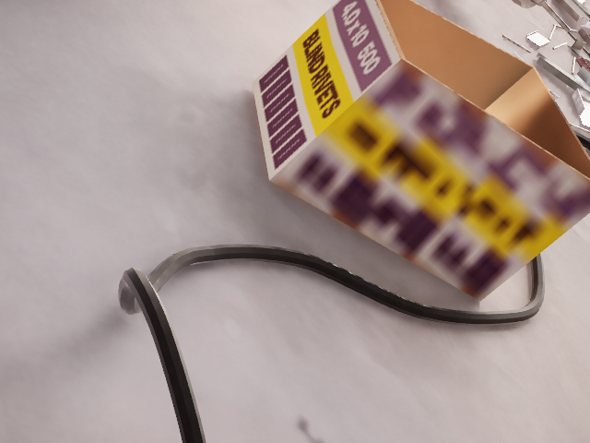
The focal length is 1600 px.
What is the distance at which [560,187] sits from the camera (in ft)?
2.385

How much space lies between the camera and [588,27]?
3.920 ft

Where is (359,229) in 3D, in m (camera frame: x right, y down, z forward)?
(0.029, 0.004, 0.732)

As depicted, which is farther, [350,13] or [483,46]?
[483,46]

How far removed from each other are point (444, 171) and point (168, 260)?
0.559 ft

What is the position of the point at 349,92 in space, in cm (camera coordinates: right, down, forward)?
(2.4, -5.6, 69.3)

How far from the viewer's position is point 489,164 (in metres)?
0.715

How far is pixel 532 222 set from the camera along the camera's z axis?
0.739 meters

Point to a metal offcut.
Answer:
(582,89)

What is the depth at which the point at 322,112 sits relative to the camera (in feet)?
2.305

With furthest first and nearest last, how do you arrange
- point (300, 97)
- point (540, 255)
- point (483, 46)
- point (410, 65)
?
point (540, 255)
point (483, 46)
point (300, 97)
point (410, 65)

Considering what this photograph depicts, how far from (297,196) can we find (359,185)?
2.8 cm

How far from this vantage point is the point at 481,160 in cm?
71.3

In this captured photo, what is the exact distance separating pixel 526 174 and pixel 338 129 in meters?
0.091

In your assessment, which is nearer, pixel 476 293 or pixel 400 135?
pixel 400 135

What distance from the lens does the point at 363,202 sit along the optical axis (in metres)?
0.722

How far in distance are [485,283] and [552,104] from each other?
0.318 ft

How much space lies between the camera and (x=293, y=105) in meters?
0.724
